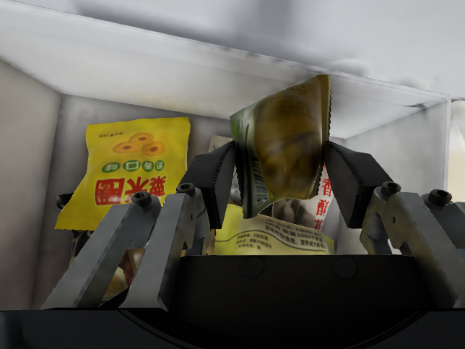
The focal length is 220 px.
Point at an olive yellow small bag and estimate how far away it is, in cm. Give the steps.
Position in the image: (282, 142)
Opposite edges: (278, 91), (293, 198)
Span in the image = sqrt((293 - 278)**2 + (198 - 91)**2) = 108 px
Physical span ~ 5.3 cm
Distance = focal length * physical span / span in the image = 220 * 5.3 / 108 = 10.8 cm
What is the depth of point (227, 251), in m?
0.18
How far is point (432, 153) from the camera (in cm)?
14.5
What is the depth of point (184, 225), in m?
0.06
